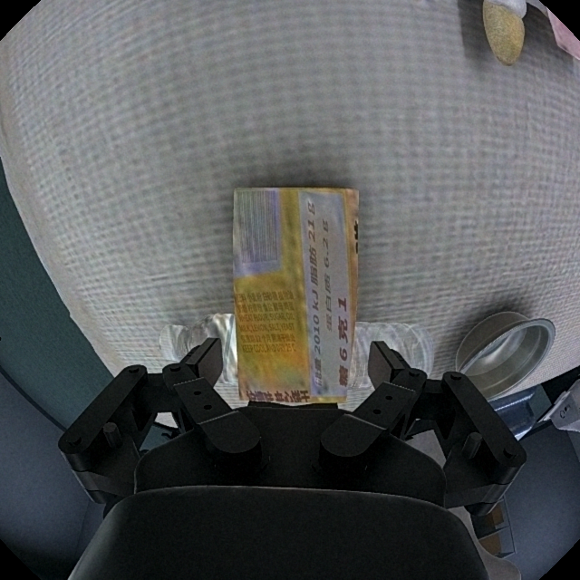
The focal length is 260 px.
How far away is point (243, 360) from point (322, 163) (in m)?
0.130

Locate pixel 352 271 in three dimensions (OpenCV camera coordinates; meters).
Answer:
(0.035, -0.010, 0.145)

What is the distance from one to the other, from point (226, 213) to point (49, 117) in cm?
18.3

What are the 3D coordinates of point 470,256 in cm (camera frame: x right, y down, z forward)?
(14.8, -2.8, 17.9)

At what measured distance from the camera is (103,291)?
214mm

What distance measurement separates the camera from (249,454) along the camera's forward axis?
0.052 metres

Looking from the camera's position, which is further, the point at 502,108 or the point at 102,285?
the point at 102,285

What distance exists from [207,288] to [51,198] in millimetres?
175

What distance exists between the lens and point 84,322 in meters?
0.243

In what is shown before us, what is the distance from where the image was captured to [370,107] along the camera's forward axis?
125mm

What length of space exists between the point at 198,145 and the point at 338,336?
147mm

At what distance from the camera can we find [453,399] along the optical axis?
0.080 m

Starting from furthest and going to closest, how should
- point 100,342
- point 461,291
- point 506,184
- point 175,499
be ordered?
1. point 100,342
2. point 461,291
3. point 506,184
4. point 175,499

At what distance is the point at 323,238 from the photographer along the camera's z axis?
0.143 metres

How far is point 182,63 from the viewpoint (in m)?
0.109

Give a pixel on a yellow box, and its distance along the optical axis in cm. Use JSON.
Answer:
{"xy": [301, 311], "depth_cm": 14.9}

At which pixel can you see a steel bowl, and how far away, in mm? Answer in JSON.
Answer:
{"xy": [506, 345], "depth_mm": 235}

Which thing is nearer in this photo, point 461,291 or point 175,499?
point 175,499

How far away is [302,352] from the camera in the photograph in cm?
15.3
